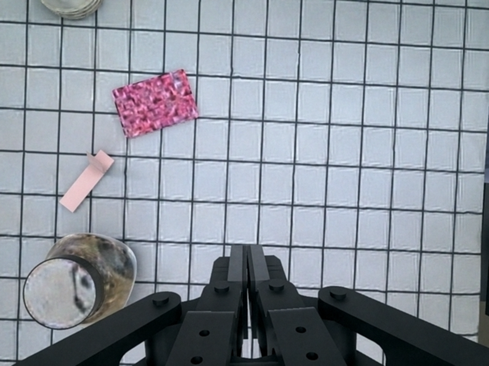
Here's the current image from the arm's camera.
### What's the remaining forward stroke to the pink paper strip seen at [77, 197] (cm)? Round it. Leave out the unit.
24

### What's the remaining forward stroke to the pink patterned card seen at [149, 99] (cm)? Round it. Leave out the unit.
26

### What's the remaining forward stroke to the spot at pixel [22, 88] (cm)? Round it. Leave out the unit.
26

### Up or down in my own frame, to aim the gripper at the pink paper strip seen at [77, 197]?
down

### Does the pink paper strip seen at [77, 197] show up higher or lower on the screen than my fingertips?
higher

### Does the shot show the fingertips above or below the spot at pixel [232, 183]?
below

